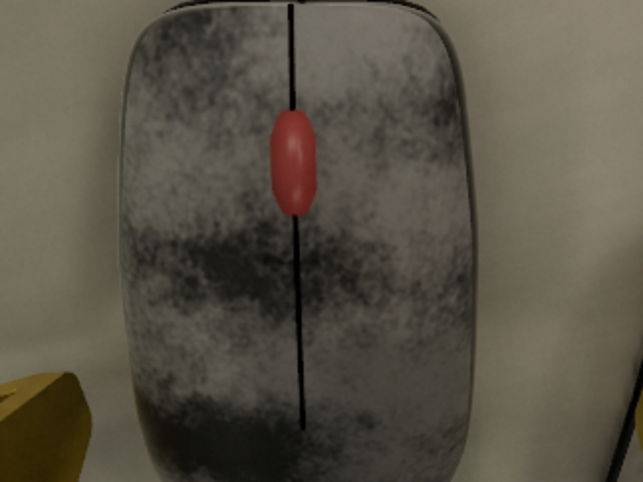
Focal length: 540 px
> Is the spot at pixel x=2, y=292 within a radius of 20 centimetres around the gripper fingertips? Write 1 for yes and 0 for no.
1
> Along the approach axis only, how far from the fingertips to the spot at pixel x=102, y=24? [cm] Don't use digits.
Three centimetres.
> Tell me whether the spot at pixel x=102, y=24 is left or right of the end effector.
Left.
